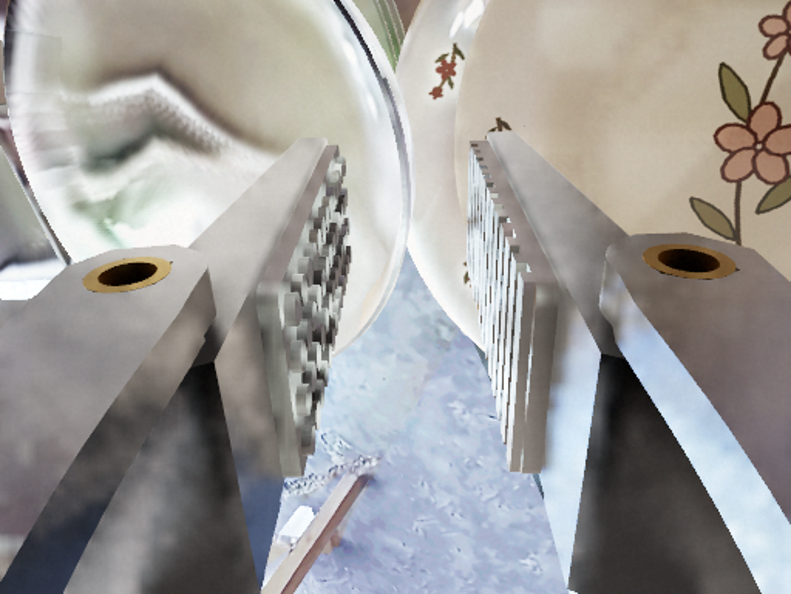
To be level with the spot at <247, 147>, the gripper must still advance 7 cm.
To be level with the spot at <405, 56>, the gripper must still advance 13 cm.
To be level with the spot at <703, 178>, the gripper must still advance 11 cm.
The in-plane displacement between the gripper axis and the spot at <405, 56> amounts to 0 cm left and 1 cm up.
To center on the spot at <703, 178>, the arm must translate right.
